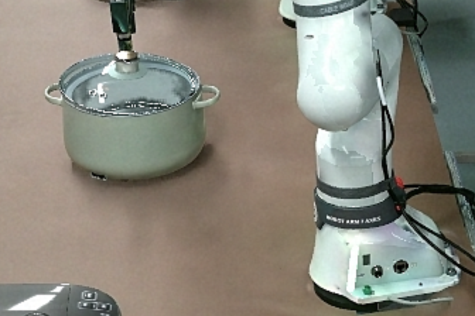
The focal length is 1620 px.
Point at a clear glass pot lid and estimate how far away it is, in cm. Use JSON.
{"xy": [127, 81], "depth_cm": 277.5}
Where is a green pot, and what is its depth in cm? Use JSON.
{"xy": [161, 131], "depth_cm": 273.7}
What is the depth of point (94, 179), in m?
2.809
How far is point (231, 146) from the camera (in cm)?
289.1
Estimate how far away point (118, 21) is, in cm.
269.3
